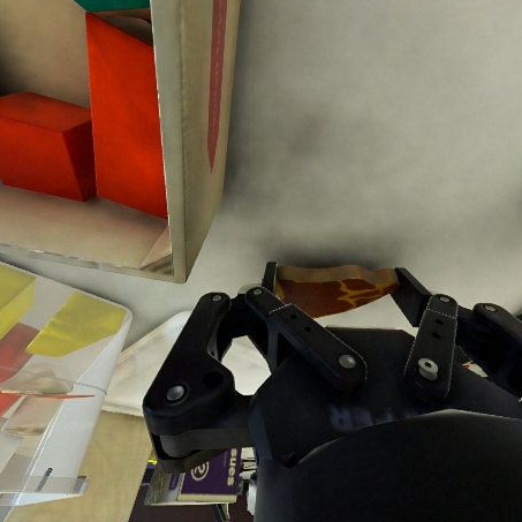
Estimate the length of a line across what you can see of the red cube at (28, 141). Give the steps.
True size ≈ 3.8 cm
Edge pixels: (19, 187), (39, 94)
Size in pixels = √((39 - 19)² + (187 - 94)²) = 95 px
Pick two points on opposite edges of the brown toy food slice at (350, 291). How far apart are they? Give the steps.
True size ≈ 7.9 cm
Edge pixels: (277, 293), (393, 290)
Size in pixels = √((393 - 277)² + (293 - 290)²) = 116 px
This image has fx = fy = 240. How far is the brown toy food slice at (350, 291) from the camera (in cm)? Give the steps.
Depth = focal length × true size / size in pixels = 240 × 7.9 / 116 = 16.3 cm
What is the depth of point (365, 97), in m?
0.104
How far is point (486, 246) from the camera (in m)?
0.164
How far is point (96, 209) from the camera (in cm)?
10.1
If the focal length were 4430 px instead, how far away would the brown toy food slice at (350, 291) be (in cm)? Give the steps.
Depth = focal length × true size / size in pixels = 4430 × 7.9 / 116 = 301.7 cm
